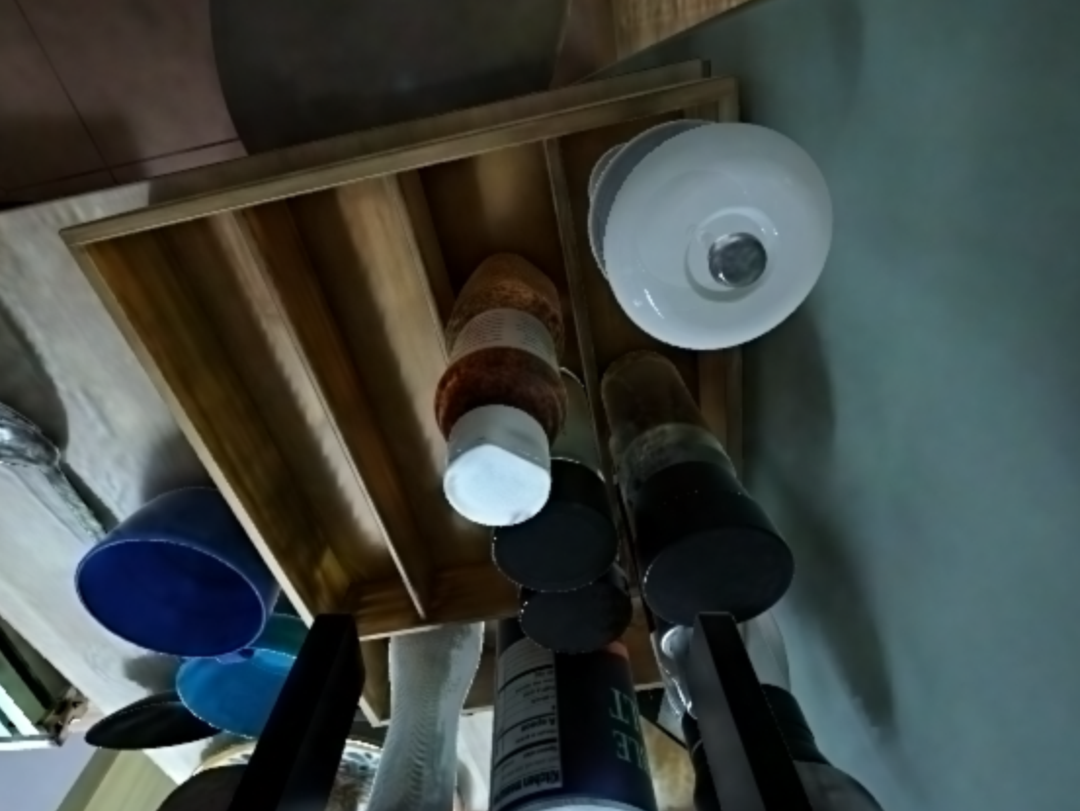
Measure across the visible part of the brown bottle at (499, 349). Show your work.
True size ~ 4.7 cm
Endpoints: (445, 346), (562, 353)
Size in the image = sqrt((562 - 445)**2 + (353 - 346)**2) = 117 px
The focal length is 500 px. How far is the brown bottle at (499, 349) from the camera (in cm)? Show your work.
Distance = focal length * true size / size in the image = 500 * 4.7 / 117 = 20.1 cm
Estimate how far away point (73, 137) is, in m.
1.050
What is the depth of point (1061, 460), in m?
0.095
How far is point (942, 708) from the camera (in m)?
0.144
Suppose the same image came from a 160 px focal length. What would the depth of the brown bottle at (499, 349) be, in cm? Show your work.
Distance = focal length * true size / size in the image = 160 * 4.7 / 117 = 6.4 cm
